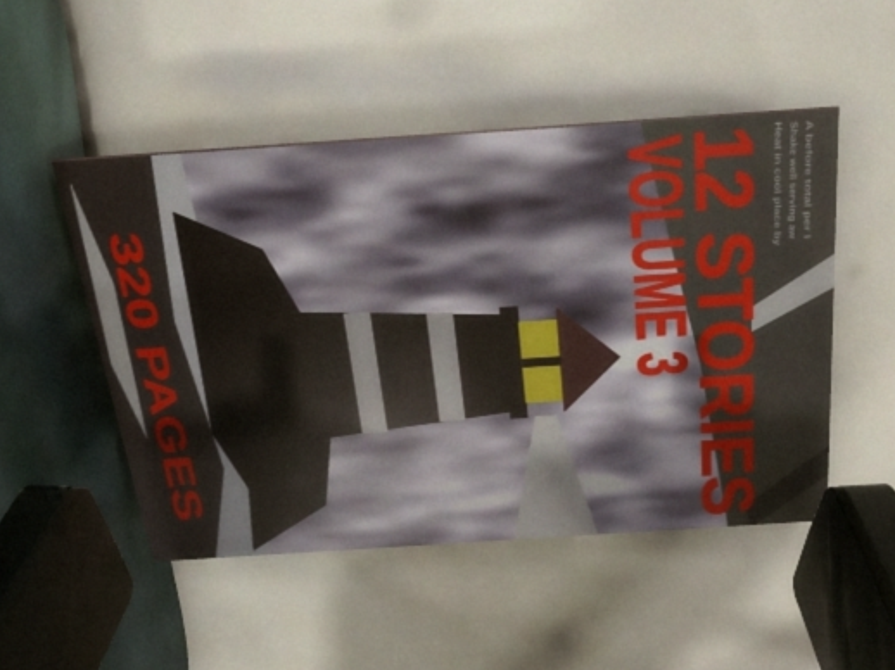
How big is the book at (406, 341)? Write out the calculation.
Real span ≈ 17.0 cm
Opposite edges: (103, 362), (832, 313)
Span in the image = sqrt((832 - 103)^2 + (362 - 313)^2) = 731 px
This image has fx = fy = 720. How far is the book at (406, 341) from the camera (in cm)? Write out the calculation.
Distance from the camera = focal length * real span / span in the image = 720 * 17.0 / 731 = 16.7 cm
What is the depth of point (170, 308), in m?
0.165
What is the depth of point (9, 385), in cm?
14.6
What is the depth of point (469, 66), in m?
0.181
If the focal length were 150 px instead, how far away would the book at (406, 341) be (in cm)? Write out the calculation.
Distance from the camera = focal length * real span / span in the image = 150 * 17.0 / 731 = 3.5 cm
